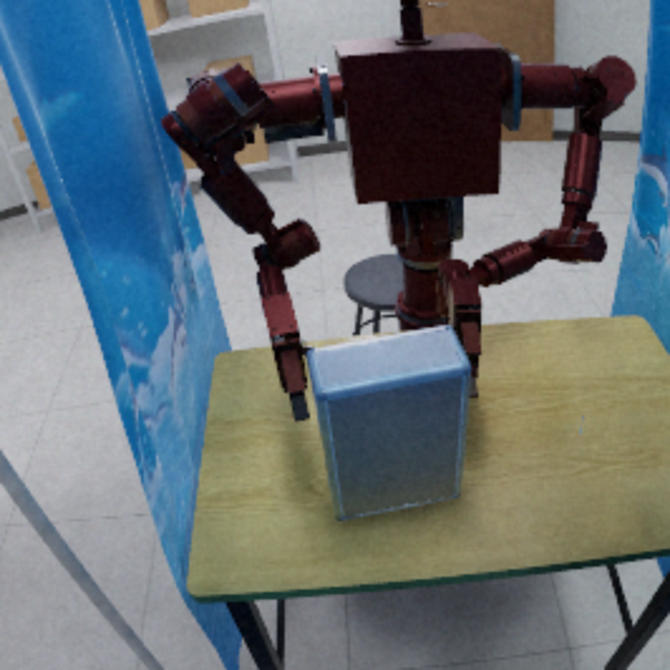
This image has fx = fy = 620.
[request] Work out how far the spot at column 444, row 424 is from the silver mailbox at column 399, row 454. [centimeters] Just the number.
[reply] 8
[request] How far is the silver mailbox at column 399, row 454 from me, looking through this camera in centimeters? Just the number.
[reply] 88
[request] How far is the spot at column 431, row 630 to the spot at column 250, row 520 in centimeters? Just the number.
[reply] 83
